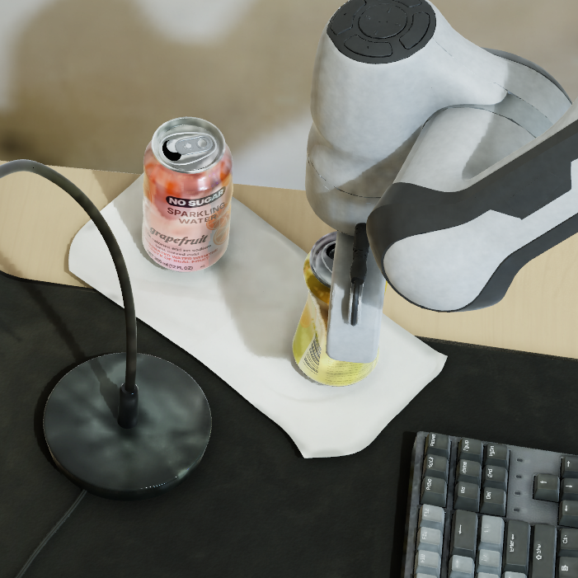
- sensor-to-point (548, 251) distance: 233 centimeters
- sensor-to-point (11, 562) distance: 214 centimeters
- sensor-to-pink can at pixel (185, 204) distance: 222 centimeters
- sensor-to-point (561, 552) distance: 214 centimeters
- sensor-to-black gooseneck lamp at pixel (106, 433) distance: 218 centimeters
